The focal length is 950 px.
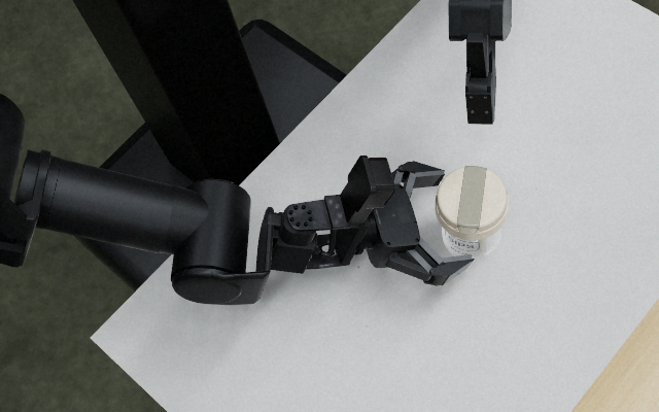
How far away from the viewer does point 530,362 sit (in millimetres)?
1089

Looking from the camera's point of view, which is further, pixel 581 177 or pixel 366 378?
pixel 581 177

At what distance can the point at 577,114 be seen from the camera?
3.993 ft

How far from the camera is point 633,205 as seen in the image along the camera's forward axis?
1.154 m

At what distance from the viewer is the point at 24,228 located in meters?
0.919

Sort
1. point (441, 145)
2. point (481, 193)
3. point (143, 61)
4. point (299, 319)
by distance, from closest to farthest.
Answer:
point (481, 193)
point (299, 319)
point (441, 145)
point (143, 61)

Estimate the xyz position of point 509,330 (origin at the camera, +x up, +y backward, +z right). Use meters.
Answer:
(-0.144, -1.108, 0.209)

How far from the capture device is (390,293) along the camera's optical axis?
1.147 meters

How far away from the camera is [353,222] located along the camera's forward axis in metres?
1.022

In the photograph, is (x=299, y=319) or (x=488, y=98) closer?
(x=488, y=98)

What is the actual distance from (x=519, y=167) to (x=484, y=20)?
0.312 m

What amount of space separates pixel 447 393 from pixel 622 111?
1.406ft

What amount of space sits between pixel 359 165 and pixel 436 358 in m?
0.268

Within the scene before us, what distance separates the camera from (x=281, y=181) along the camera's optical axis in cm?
123.2

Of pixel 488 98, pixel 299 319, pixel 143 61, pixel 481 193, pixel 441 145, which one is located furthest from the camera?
pixel 143 61

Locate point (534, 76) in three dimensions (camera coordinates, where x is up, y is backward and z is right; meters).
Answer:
(0.169, -1.249, 0.269)

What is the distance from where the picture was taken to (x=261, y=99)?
5.167 ft

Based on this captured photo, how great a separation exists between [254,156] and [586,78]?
0.639 m

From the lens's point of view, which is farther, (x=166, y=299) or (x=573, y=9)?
(x=573, y=9)

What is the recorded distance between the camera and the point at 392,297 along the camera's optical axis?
1.144 m

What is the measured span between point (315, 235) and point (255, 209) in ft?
0.640

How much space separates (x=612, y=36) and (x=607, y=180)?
214mm

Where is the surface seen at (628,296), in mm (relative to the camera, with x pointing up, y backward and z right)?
(-105, -1107, 347)
